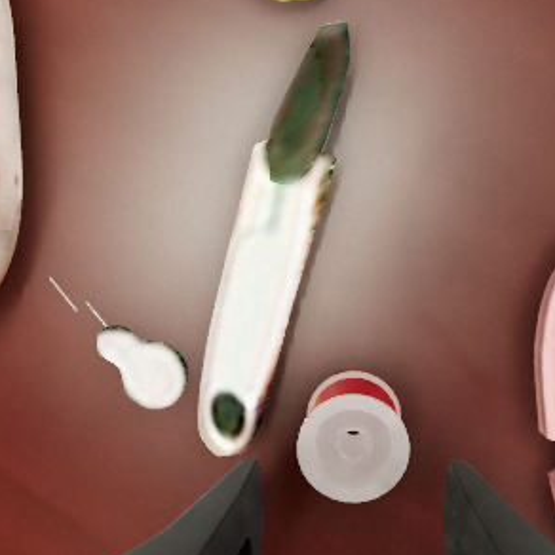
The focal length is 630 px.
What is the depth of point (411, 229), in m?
0.145
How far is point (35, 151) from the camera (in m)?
0.144
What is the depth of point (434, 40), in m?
0.139
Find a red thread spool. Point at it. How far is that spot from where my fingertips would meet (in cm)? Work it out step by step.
Where the fingertips would meet: at (353, 485), depth: about 11.6 cm
Red thread spool: at (352, 398), depth: about 12.2 cm
Forward = object depth - fingertip depth = 12.2 - 11.6 = 0.6 cm
Right of the fingertips: about 0.0 cm
Down from the fingertips: about -1.6 cm
Straight-line distance = sqrt(forward^2 + right^2 + down^2) = sqrt(0.6^2 + 0.0^2 + (-1.6)^2) = 1.7 cm
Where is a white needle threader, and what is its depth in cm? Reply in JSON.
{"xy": [158, 363], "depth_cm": 14.9}
